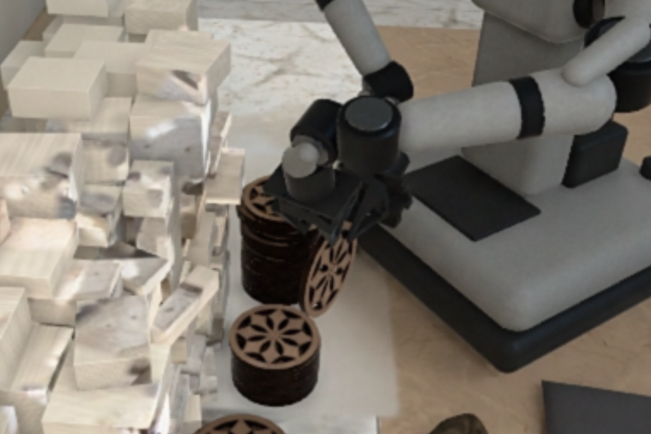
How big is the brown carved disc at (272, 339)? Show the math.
Real size: about 13.5 cm
Endpoints: (228, 339), (319, 339)
Size in the image = 319 - 228 = 91 px
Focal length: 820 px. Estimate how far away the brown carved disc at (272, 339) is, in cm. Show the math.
Distance = focal length * real size / size in the image = 820 * 13.5 / 91 = 121.6 cm
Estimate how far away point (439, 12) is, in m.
2.527
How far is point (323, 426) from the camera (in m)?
1.201
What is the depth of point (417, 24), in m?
2.445
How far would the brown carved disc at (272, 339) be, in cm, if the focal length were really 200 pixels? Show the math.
Distance = focal length * real size / size in the image = 200 * 13.5 / 91 = 29.7 cm
